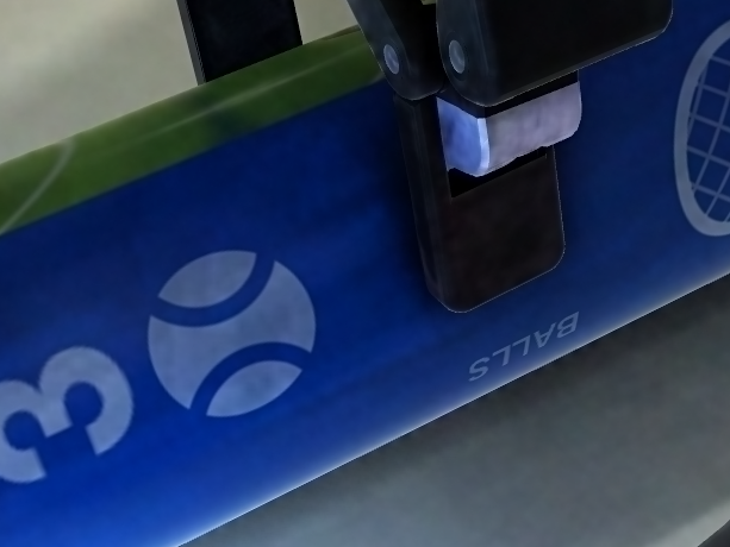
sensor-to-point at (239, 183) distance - 9 inches.
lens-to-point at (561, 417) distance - 10 inches.
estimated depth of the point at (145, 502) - 8 inches.
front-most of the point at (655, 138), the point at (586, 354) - The point at (655, 138).
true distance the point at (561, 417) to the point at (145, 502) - 3 inches.
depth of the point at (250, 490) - 9 inches.
